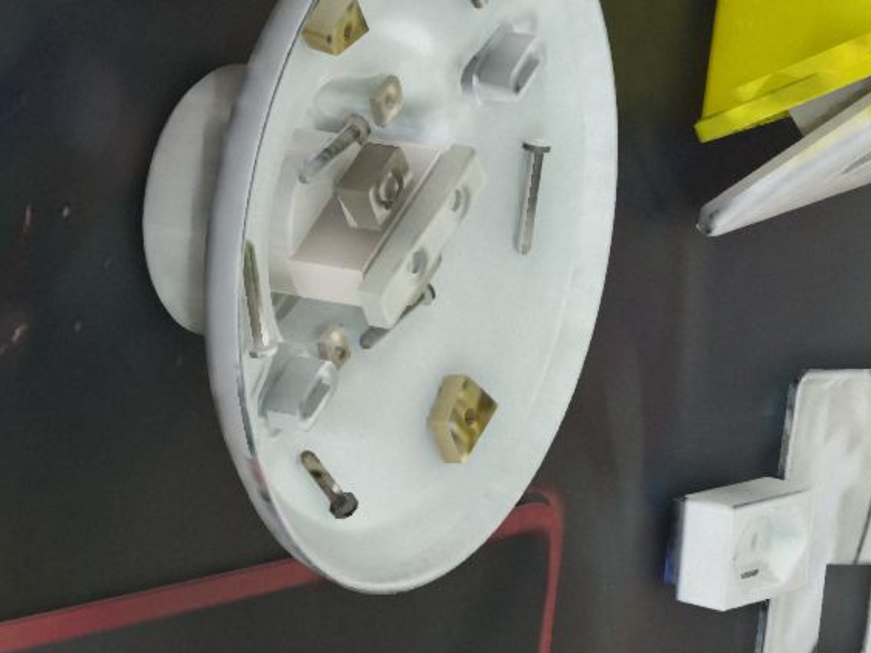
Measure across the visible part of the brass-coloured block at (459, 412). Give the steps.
True span ≈ 1.5 cm
Endpoints: (438, 448), (477, 384)
Apparent span = sqrt((477 - 438)^2 + (448 - 384)^2) = 75 px
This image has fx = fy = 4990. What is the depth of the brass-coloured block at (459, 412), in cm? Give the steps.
Depth = focal length * true span / apparent span = 4990 * 1.5 / 75 = 99.8 cm
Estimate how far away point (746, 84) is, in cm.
112.2
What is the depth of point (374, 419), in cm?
96.9
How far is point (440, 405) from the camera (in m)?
0.983
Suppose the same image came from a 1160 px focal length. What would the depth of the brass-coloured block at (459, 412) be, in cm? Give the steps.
Depth = focal length * true span / apparent span = 1160 * 1.5 / 75 = 23.2 cm
